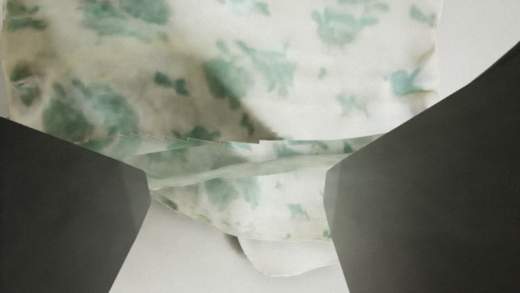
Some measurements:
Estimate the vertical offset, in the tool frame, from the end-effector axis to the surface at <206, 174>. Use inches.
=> 0.5 inches down
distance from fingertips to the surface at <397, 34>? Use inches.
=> 2.6 inches
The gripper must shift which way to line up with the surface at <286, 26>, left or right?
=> right
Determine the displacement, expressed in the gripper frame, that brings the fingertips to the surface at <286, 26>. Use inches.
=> 0.6 inches to the right, then 1.6 inches up, then 0.8 inches forward
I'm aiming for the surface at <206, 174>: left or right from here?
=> left
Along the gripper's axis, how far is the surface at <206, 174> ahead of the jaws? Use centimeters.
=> 2.4 centimeters
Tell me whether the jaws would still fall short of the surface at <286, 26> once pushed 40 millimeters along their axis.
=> no
